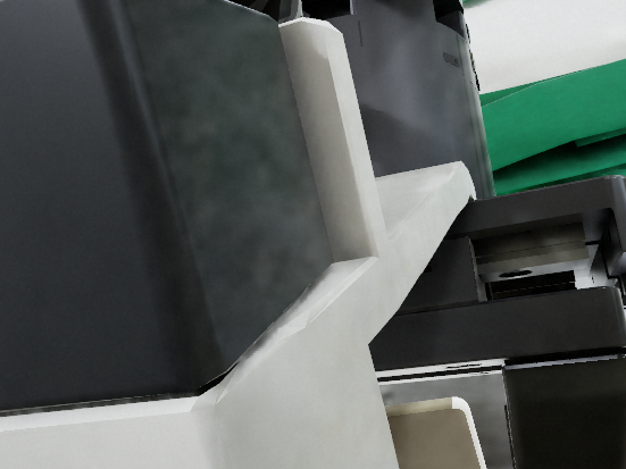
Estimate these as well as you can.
In the real scene, the green strip at <623, 106> and the spot at <344, 91> are separated by 6.6 inches, point to point.
From where the picture was taken, the green strip at <623, 106> is about 7.7 inches away.
The z-distance from the camera to the spot at <505, 133> is 8.2 inches.
By my estimate, the spot at <376, 266> is 2.4 inches from the camera.
